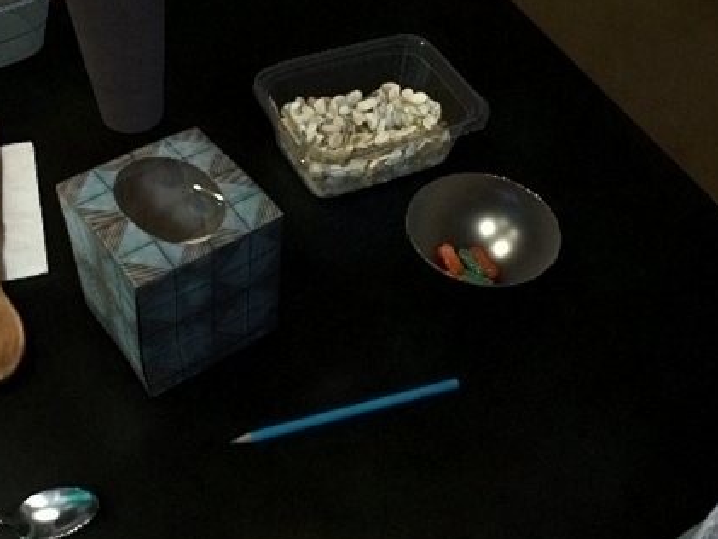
Prompt: Can you estimate how far the point at [190, 321] is from the patterned tissue box at [159, 309]?
Response: approximately 3.8cm

Prompt: What is the distance between the camera and the patterned tissue box at [159, 309]?
Response: approximately 55.1cm

Prompt: How far off is the small shiny bowl at [471, 214] from whoever took this picture?
Response: approximately 73.7cm

Prompt: Tell me how far into the scene the point at [556, 316] sits, measured from the camera.
Response: approximately 70.1cm

